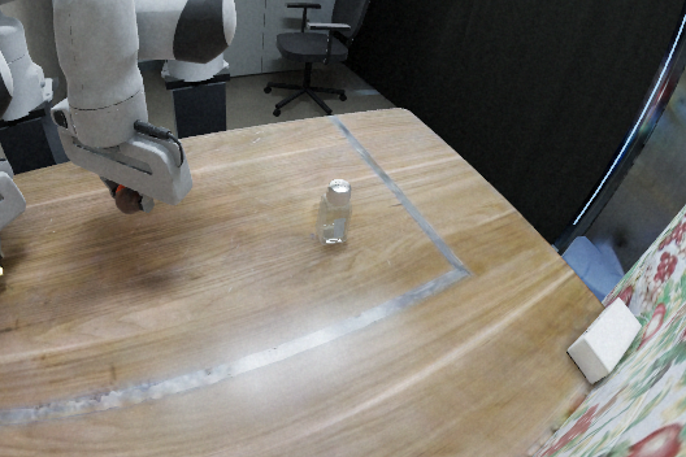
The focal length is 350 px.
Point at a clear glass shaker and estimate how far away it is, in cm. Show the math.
Location: (337, 221)
Opposite edges: (317, 217), (349, 223)
Apparent size = √((349 − 317)² + (223 − 217)²) = 33 px
Actual size ≈ 4.7 cm
Depth = focal length × actual size / apparent size = 350 × 4.7 / 33 = 49.8 cm
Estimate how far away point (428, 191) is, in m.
0.637
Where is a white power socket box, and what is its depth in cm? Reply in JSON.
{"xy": [591, 348], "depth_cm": 35.5}
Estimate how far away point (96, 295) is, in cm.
38.0
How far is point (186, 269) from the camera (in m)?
0.440
